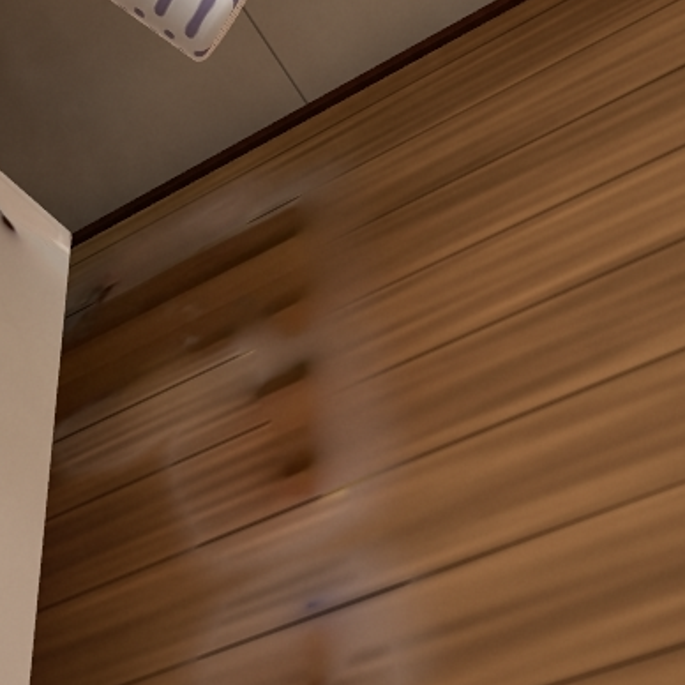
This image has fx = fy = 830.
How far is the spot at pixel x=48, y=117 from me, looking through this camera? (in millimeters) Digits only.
1027
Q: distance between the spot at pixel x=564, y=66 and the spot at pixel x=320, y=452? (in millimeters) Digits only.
488
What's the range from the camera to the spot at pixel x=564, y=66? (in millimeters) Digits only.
882
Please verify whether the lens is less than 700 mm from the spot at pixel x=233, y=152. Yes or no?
No
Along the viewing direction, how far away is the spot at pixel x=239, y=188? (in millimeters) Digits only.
1048
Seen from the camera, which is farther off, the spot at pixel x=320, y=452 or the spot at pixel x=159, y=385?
spot at pixel x=159, y=385
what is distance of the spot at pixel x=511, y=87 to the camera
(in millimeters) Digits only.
904
